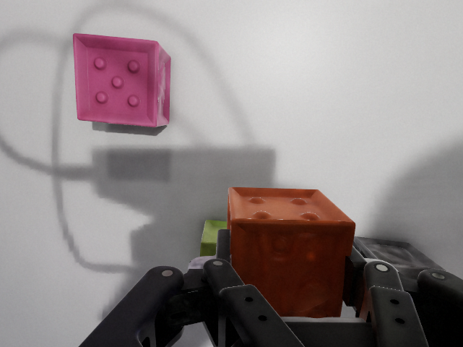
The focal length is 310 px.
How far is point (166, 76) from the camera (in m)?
0.25
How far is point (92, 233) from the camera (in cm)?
29.8
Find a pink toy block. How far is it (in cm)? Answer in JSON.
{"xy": [123, 82], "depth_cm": 21.0}
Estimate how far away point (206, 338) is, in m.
0.33
